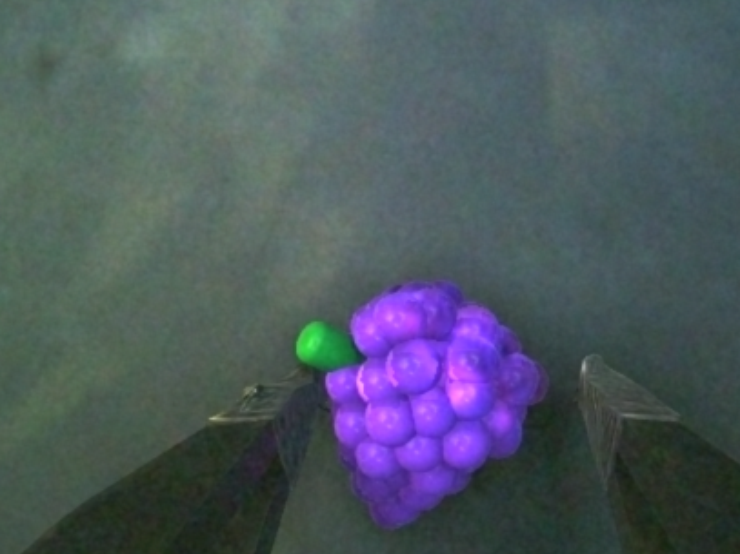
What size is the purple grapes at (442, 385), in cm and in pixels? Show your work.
Real size ~ 4.5 cm
Opposite edges: (336, 434), (521, 349)
Size in pixels = sqrt((521 - 336)**2 + (434 - 349)**2) = 204 px
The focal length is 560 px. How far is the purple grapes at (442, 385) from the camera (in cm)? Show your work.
Distance = focal length * real size / size in pixels = 560 * 4.5 / 204 = 12.4 cm
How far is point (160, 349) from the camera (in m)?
0.16
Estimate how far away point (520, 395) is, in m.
0.12
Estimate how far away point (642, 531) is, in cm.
11.3
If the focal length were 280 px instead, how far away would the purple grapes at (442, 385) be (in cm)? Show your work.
Distance = focal length * real size / size in pixels = 280 * 4.5 / 204 = 6.2 cm
